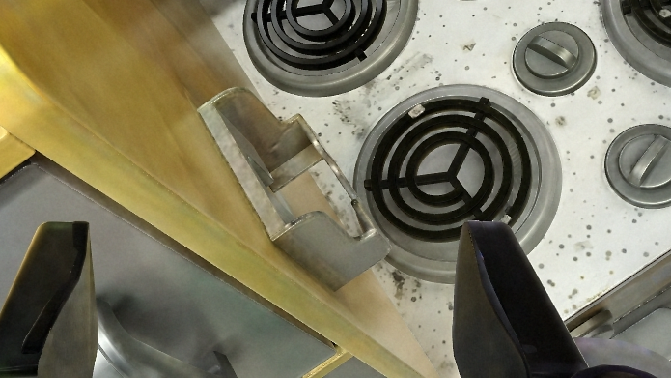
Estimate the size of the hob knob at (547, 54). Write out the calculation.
Real size ≈ 3.5 cm
Edges: (524, 54), (580, 54)
Size in pixels = 580 - 524 = 56 px
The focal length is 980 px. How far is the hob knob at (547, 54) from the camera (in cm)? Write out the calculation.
Depth = focal length · real size / size in pixels = 980 · 3.5 / 56 = 61.2 cm
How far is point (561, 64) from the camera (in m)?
0.63
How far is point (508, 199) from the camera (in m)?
0.61
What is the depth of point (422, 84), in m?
0.68
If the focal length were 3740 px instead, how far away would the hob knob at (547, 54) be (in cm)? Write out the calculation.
Depth = focal length · real size / size in pixels = 3740 · 3.5 / 56 = 233.8 cm
